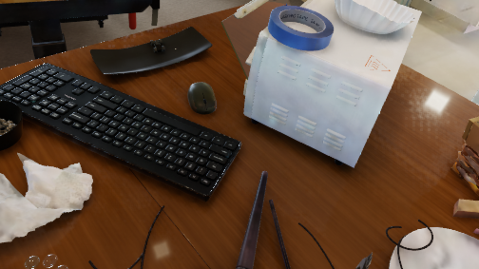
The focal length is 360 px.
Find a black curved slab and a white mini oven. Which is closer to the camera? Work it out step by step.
Black curved slab: at (143, 57), depth ≈ 83.4 cm
White mini oven: at (316, 89), depth ≈ 58.9 cm
Compare the depths: 58.9 < 83.4
Answer: white mini oven
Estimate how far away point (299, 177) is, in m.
0.629
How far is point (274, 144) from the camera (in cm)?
68.1
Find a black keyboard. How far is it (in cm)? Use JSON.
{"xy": [86, 109], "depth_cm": 64.6}
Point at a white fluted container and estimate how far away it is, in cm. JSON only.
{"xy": [382, 18], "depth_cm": 61.7}
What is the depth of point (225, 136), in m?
0.661
